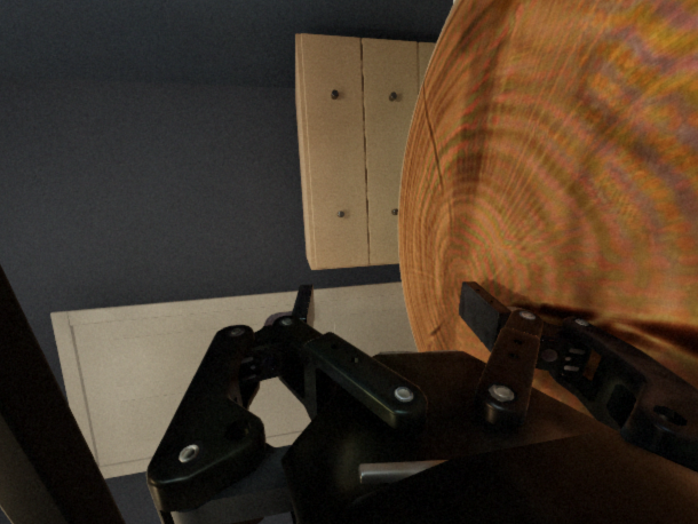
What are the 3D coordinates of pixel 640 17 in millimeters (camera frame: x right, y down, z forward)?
(93, -78, 89)

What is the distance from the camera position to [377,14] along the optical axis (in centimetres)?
91.5

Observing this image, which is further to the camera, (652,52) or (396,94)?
(396,94)

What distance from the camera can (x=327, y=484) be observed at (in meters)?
0.055

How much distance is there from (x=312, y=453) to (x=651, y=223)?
0.401 ft

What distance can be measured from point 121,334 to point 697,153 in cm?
179.6

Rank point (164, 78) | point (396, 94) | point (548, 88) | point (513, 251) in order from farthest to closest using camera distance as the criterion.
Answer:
point (164, 78), point (396, 94), point (513, 251), point (548, 88)

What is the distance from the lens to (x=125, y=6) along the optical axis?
82.5 cm

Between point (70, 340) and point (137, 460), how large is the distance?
0.719m

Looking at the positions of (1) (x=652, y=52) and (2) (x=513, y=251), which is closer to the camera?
(1) (x=652, y=52)

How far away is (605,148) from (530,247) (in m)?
0.049

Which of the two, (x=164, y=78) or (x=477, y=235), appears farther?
(x=164, y=78)

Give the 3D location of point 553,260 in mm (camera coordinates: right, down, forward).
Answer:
(91, -1, 123)

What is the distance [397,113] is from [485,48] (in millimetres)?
935

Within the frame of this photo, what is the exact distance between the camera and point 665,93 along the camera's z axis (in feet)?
0.275

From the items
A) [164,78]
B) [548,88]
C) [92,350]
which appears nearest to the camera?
[548,88]

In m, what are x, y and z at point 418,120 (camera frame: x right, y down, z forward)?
(0.062, -0.126, 0.246)

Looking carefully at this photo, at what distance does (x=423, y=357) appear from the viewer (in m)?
0.094

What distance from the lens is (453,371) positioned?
0.286ft

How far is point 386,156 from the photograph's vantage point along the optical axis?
1000 millimetres

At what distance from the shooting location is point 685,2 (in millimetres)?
79

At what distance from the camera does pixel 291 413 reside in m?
1.547

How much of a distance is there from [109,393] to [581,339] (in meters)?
1.909
